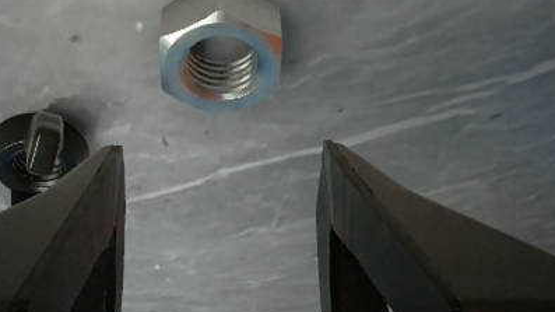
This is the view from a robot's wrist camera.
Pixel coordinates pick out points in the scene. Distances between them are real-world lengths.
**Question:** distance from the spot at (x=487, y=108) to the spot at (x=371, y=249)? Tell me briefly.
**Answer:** About 97 millimeters.

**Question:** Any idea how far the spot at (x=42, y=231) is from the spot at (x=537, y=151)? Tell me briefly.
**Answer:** Roughly 140 millimeters in a straight line.

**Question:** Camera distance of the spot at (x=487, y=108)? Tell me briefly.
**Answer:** Roughly 206 millimeters from the viewpoint.

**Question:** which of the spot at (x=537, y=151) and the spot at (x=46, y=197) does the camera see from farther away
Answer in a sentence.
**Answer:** The spot at (x=537, y=151) is further away.

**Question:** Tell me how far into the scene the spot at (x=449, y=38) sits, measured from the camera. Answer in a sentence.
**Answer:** That's 192 millimeters.

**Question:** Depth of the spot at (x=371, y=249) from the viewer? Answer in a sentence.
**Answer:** It's roughly 117 millimeters from the lens.

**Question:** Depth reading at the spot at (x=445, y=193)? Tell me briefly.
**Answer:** About 225 millimeters.

